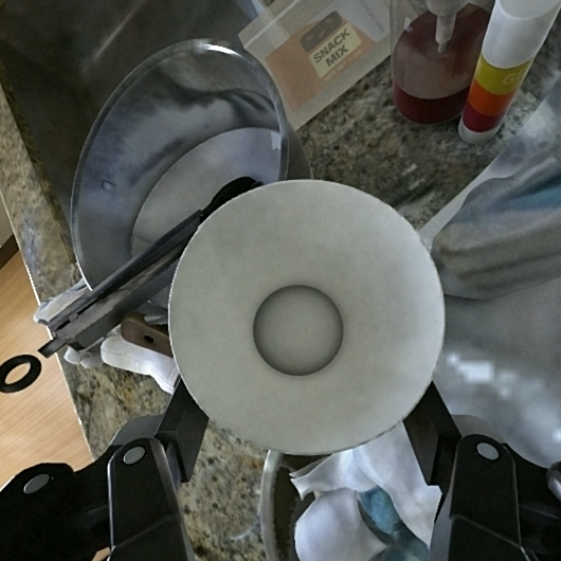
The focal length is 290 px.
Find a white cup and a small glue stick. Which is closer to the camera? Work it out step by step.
White cup: pixel (321, 350), depth ≈ 19.2 cm
Small glue stick: pixel (525, 2), depth ≈ 14.2 cm
Compare the depths: 14.2 < 19.2
Answer: small glue stick
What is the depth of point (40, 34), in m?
0.606
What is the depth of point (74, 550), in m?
0.068
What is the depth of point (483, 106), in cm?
20.4
